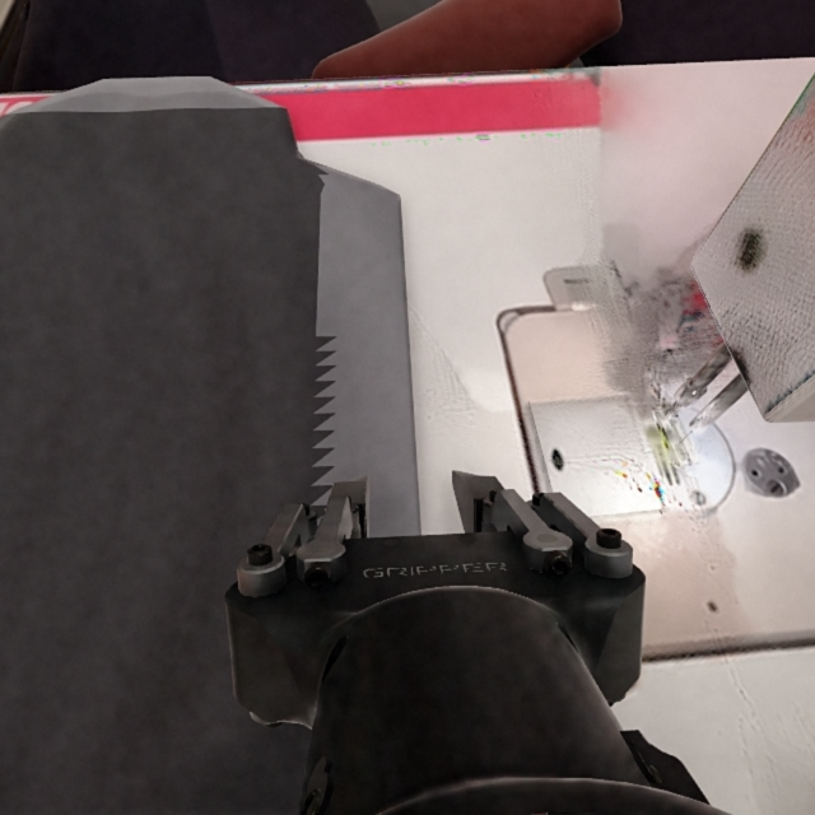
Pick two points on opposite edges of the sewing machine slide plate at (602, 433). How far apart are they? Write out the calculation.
Actual size ~ 6.3 cm
Edges: (585, 394), (616, 513)
Size in pixels = sqrt((616 - 585)**2 + (513 - 394)**2) = 123 px
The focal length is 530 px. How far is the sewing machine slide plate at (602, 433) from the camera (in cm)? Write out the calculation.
Depth = focal length * actual size / size in pixels = 530 * 6.3 / 123 = 27.1 cm
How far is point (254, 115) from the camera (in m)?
0.375
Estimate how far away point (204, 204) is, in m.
0.330
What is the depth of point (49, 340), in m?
0.278
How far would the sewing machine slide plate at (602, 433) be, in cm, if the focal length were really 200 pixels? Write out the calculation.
Depth = focal length * actual size / size in pixels = 200 * 6.3 / 123 = 10.2 cm
